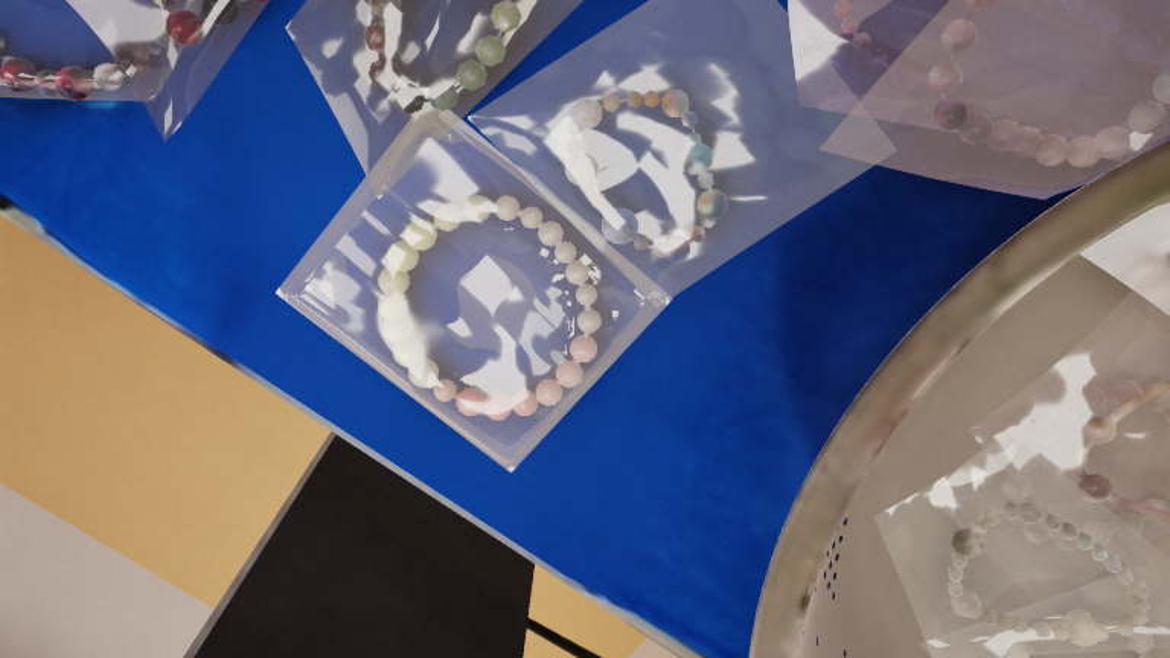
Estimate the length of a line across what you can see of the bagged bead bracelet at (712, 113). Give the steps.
True size ≈ 7.2 cm
Edge pixels: (566, 210), (793, 61)
Size in pixels = √((793 − 566)² + (210 − 61)²) = 272 px
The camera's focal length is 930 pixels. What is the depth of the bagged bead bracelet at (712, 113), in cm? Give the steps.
Depth = focal length × true size ÷ size in pixels = 930 × 7.2 ÷ 272 = 24.6 cm
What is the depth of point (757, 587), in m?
0.302
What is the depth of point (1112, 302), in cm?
26.7
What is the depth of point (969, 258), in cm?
26.6
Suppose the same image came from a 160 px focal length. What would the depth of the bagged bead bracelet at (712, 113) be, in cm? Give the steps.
Depth = focal length × true size ÷ size in pixels = 160 × 7.2 ÷ 272 = 4.2 cm
